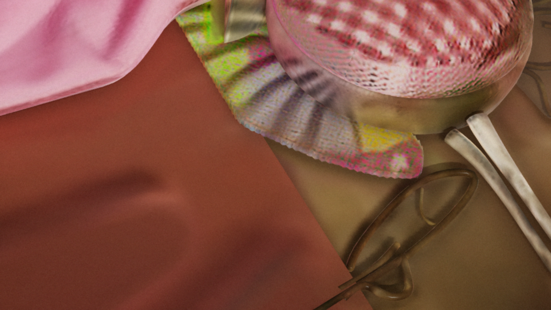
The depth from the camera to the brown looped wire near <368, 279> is 22.2 inches.
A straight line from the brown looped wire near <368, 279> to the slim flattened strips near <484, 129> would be 2.4 inches long.
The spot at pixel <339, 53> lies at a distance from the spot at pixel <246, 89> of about 1.1 inches.
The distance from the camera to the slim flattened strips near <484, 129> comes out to 23.6 inches.
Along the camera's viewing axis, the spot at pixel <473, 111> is 23.8 inches out.
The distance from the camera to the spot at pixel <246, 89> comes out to 23.8 inches.
